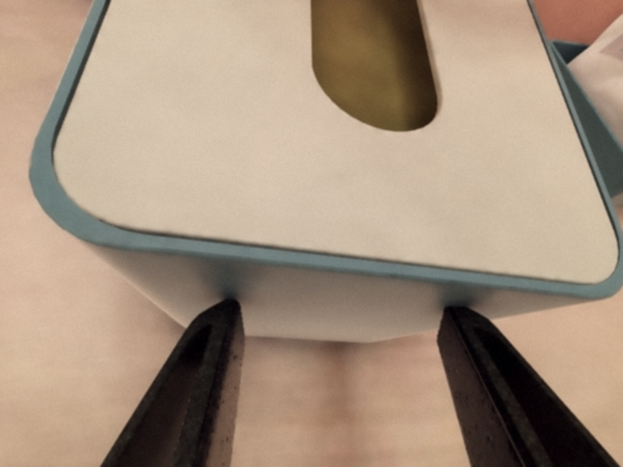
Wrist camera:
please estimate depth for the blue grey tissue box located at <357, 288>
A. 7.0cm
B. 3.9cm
A.
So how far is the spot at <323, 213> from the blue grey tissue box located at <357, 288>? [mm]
16mm
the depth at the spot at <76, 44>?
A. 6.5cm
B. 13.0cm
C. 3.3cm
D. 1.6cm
A.
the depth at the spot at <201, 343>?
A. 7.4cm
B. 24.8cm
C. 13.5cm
A.
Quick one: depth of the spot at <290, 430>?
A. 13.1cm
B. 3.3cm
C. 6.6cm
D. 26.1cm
A.
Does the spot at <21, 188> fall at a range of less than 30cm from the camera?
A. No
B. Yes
B.
